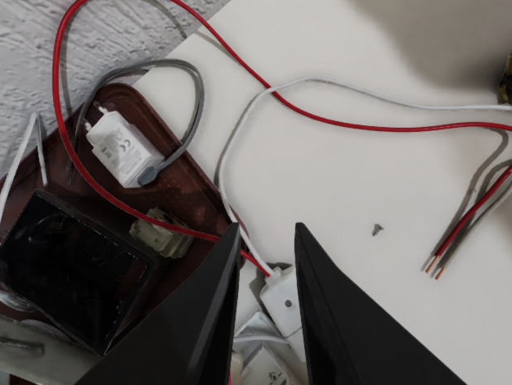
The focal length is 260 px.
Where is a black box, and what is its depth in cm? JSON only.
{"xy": [61, 292], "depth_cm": 18.4}
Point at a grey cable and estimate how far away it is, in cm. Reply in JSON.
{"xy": [199, 116], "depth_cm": 20.0}
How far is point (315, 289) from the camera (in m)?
0.070
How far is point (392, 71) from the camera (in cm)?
19.5
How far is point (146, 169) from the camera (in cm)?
19.9
